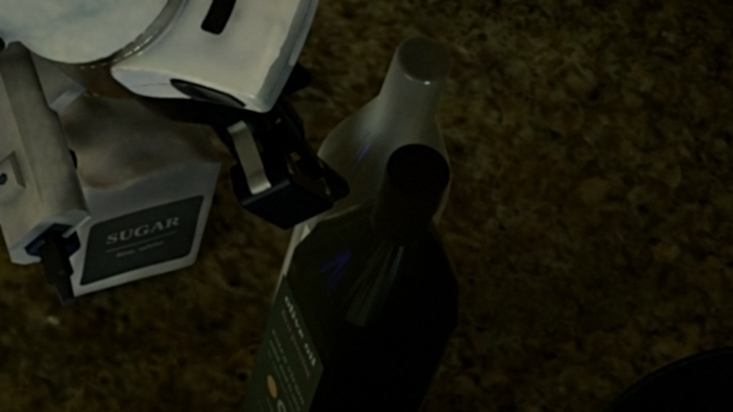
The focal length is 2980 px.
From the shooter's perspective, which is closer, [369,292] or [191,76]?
[191,76]

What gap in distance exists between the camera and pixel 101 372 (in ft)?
5.679

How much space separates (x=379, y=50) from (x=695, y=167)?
213mm

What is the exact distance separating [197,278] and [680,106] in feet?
1.134

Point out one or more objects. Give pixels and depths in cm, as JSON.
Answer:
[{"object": "bottle", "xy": [427, 177], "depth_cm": 147.4}]

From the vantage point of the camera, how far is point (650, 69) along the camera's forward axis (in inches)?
75.46

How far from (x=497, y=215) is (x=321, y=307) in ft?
1.024

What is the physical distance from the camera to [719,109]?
1910 millimetres

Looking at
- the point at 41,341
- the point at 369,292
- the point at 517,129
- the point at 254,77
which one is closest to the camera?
the point at 254,77

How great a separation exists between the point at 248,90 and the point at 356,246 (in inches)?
11.70

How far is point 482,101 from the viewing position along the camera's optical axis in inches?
73.99

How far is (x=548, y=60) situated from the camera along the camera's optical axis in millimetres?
1906

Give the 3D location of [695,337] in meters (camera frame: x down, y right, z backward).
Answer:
(0.080, 0.200, -1.817)

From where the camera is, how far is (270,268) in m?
1.788

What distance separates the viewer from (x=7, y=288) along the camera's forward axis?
174.8 cm

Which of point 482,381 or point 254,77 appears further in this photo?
point 482,381

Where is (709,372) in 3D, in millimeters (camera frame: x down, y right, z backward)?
(95, 195, -1697)

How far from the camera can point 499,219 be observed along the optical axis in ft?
6.022
